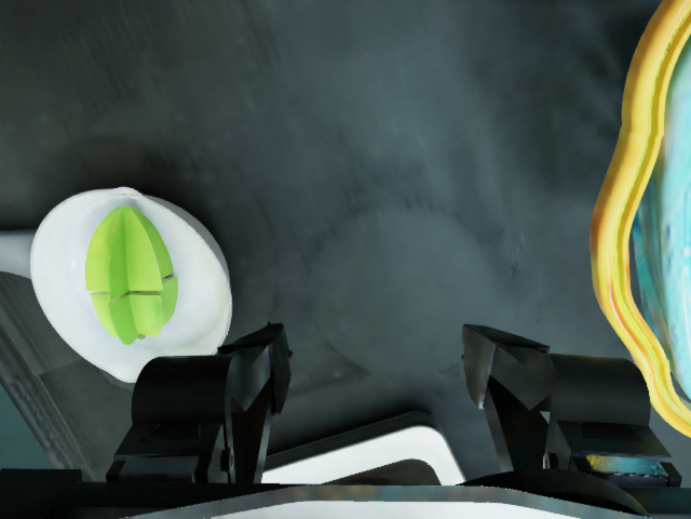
Q: What's the spatial distance between the green toy near (x=135, y=260) and point (x=98, y=170)?
a) 0.060 metres
b) 0.111 metres
c) 0.017 metres
d) 0.032 metres
A: a
Q: How far does point (x=379, y=481) lie from the point of view of this shot?
a) 1.294 metres
b) 0.373 metres
c) 0.695 metres
d) 0.200 metres
A: b
Q: Distance from camera to the green toy near (x=135, y=260): does it exceed 0.8 metres?
a) No
b) Yes
A: a
Q: Which sits further from the lens, point (x=159, y=434) or point (x=429, y=428)?
a) point (x=429, y=428)
b) point (x=159, y=434)
A: a
Q: Checking: how far is point (x=290, y=397) from my camera right now?
a) 0.846 metres
b) 0.184 metres
c) 0.395 metres
A: c
Q: Point (x=290, y=397) and point (x=429, y=428): distance?
a) 0.382 metres
b) 0.192 metres
c) 0.048 metres
d) 0.096 metres
A: d
Q: Guess how far point (x=98, y=170) is from the lens.
a) 0.592 metres
b) 0.340 metres
A: b
